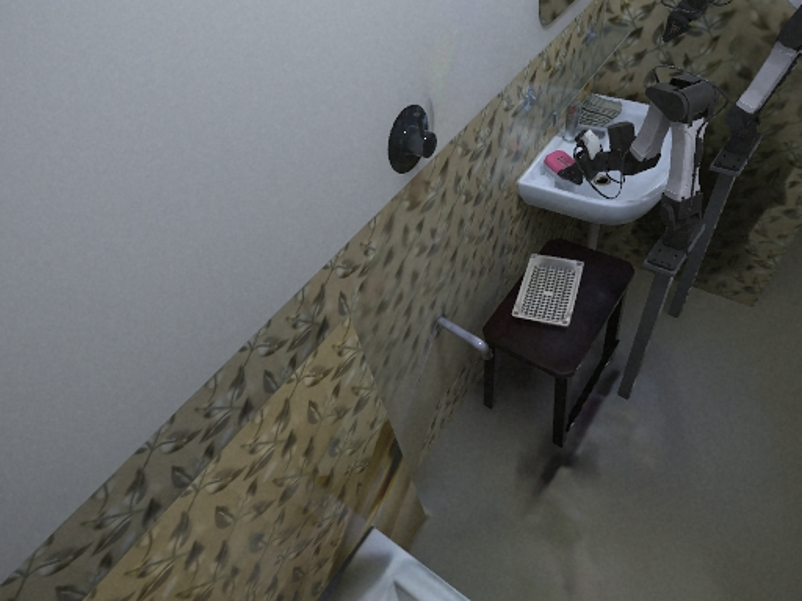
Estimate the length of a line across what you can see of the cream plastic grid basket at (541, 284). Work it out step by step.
Real span: about 17.4 cm
Opposite edges: (521, 282), (576, 296)
Span in the image = sqrt((576 - 521)^2 + (296 - 282)^2) = 57 px
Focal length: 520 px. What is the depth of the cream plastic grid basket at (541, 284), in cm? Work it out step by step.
Depth = focal length * real span / span in the image = 520 * 17.4 / 57 = 158.7 cm
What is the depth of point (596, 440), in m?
1.876
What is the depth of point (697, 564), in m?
1.586
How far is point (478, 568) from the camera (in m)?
1.671
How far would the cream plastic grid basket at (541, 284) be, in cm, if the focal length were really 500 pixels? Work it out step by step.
Depth = focal length * real span / span in the image = 500 * 17.4 / 57 = 152.6 cm
